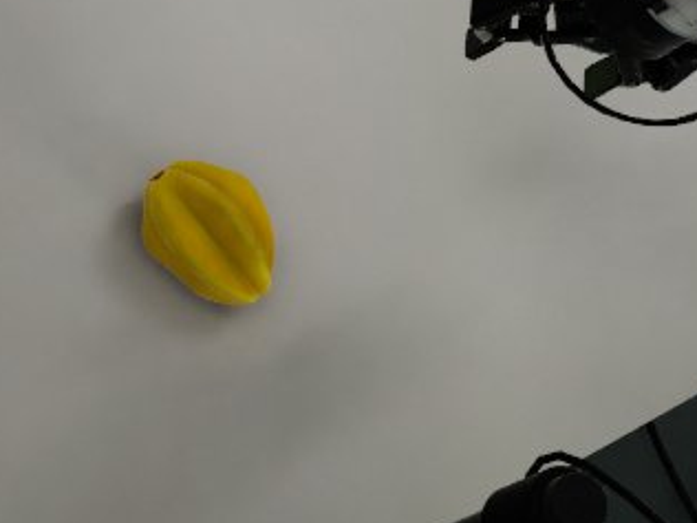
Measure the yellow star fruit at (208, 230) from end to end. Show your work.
Actual span ≈ 9.0 cm
Edges: (208, 163), (208, 300)
Span in the image = 300 - 163 = 137 px
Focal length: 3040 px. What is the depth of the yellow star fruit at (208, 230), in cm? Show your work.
Depth = focal length × actual span / span in the image = 3040 × 9.0 / 137 = 199.7 cm
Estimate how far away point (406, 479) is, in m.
2.061
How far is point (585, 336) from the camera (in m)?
2.195
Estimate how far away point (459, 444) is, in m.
2.097
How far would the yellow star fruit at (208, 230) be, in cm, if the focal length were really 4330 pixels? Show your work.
Depth = focal length × actual span / span in the image = 4330 × 9.0 / 137 = 284.5 cm
